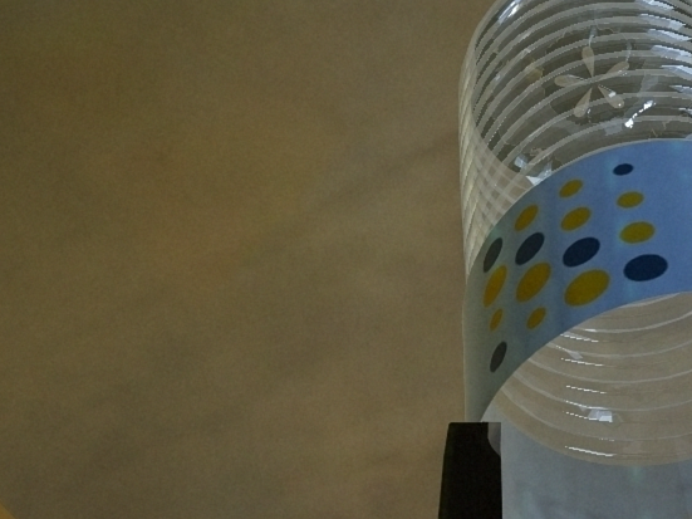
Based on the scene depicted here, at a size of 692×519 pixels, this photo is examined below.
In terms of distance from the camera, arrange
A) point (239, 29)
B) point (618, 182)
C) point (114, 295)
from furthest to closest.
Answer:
point (114, 295)
point (239, 29)
point (618, 182)

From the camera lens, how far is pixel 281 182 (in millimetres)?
359

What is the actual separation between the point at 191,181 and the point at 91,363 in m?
0.07

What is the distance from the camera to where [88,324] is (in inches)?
15.32

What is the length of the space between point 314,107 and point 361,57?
2.0 cm

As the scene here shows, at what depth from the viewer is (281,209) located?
1.191ft

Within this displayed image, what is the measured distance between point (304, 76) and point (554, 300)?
194mm

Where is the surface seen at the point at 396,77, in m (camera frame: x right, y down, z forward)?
(0.014, -0.049, 0.340)

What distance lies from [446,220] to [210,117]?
0.07 metres

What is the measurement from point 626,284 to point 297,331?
23.4 cm

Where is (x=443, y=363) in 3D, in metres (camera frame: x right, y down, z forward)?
(0.030, 0.032, 0.383)

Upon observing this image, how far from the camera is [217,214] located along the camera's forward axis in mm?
366

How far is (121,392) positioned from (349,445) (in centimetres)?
7.3

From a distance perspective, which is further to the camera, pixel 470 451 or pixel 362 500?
pixel 362 500

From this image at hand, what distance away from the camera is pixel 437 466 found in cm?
40.2

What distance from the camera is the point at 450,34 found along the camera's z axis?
0.33 metres

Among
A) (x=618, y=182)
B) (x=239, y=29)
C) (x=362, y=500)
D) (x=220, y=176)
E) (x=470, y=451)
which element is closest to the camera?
(x=470, y=451)

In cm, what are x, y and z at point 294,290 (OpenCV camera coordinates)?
(-1.5, 0.9, 37.6)

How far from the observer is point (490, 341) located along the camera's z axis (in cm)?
17.1

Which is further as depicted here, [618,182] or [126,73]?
[126,73]

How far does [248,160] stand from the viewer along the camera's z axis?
0.36 meters

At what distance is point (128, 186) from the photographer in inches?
14.36

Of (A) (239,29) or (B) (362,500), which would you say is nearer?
(A) (239,29)
